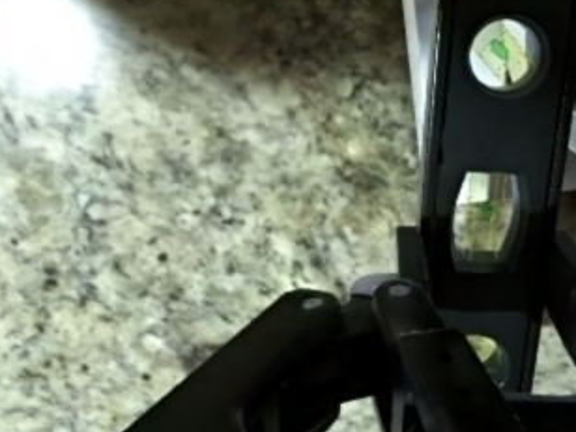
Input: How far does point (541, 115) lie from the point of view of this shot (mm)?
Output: approx. 134 mm
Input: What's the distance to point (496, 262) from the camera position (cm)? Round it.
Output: approx. 16 cm
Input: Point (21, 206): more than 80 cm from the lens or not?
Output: no
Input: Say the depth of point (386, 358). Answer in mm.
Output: approx. 119 mm
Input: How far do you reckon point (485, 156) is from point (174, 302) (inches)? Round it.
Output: approx. 9 in
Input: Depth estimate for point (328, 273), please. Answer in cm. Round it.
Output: approx. 31 cm
